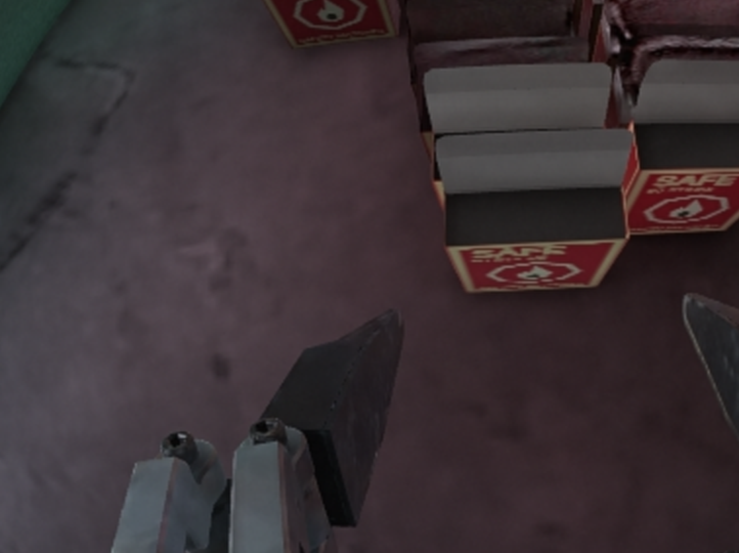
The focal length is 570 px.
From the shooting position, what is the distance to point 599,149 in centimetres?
15.1

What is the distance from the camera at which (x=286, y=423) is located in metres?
0.084

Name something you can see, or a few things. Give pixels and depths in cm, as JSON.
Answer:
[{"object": "open red box", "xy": [532, 239], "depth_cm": 17.2}]

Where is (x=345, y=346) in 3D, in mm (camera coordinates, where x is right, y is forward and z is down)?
(-5, 107, 13)

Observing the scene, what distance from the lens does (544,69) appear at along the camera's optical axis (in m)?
0.150

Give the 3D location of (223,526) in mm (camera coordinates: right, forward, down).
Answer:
(-22, 75, 35)

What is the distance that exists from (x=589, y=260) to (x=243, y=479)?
6.33 inches

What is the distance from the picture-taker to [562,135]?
0.476 ft

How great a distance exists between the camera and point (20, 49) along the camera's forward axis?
344 mm

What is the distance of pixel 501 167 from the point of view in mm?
164

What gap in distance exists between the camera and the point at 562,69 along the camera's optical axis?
14.9cm

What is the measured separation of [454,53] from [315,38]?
134 mm

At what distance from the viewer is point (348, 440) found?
0.293 feet
